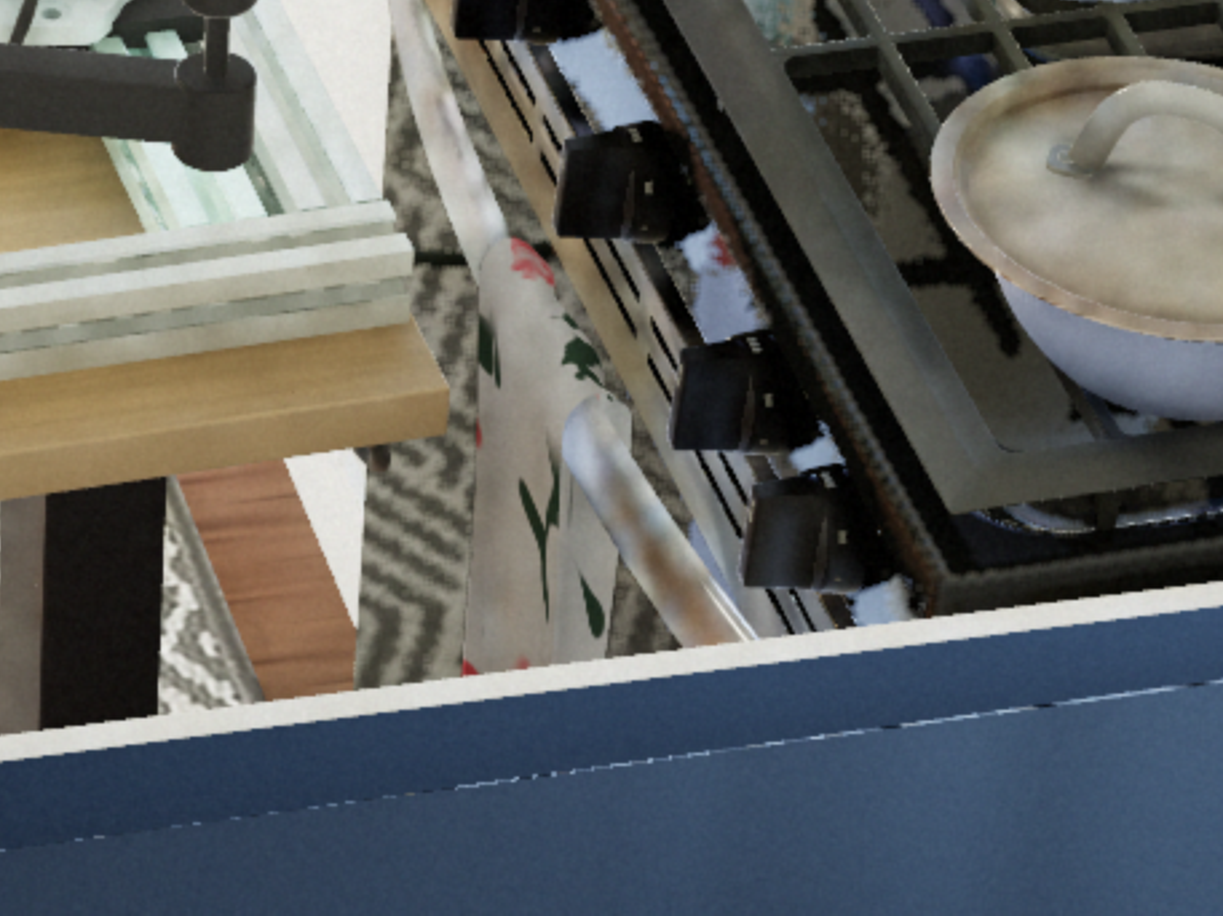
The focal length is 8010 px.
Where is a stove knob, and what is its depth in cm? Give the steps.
Pixel: (782, 547)
Endpoints: (743, 528), (866, 528)
Size in the image = 866 - 743 = 123 px
Physical size: about 5.0 cm
Depth = focal length * physical size / size in the image = 8010 * 5.0 / 123 = 325.6 cm
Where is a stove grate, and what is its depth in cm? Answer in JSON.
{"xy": [948, 443], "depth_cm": 311.7}
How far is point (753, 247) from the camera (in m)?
3.28
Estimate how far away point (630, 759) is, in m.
3.01
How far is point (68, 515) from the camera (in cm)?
359.1
